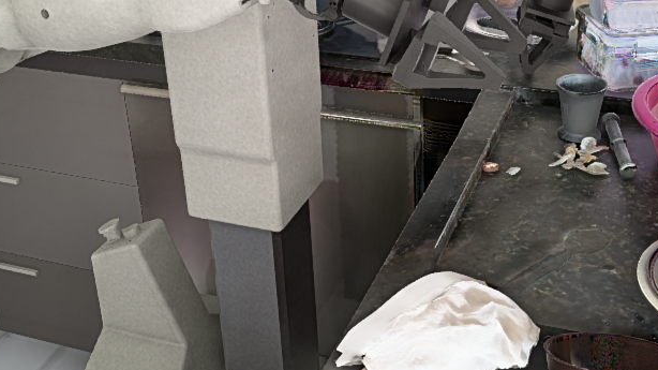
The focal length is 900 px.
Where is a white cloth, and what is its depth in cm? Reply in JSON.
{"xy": [445, 334], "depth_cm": 87.0}
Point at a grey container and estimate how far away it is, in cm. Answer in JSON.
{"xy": [583, 116], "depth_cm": 129.8}
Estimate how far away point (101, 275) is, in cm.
151.2
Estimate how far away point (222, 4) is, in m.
0.808
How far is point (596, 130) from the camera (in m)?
1.333
